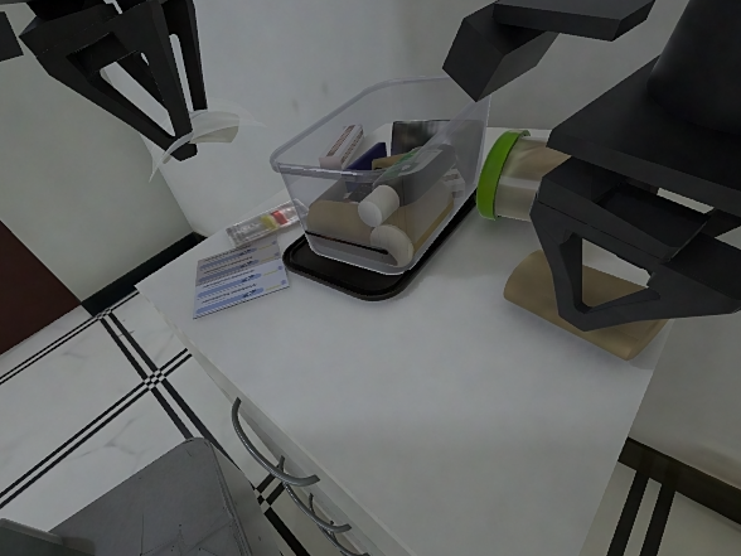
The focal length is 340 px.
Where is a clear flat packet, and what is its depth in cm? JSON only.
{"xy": [282, 218], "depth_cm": 38.3}
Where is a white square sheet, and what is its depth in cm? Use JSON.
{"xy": [217, 120], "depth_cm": 22.3}
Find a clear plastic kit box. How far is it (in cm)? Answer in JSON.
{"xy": [378, 208], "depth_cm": 22.8}
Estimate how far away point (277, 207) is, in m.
0.409
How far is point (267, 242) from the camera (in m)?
0.360
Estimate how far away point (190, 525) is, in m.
0.549
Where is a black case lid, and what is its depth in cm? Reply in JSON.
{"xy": [314, 264], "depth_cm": 31.2}
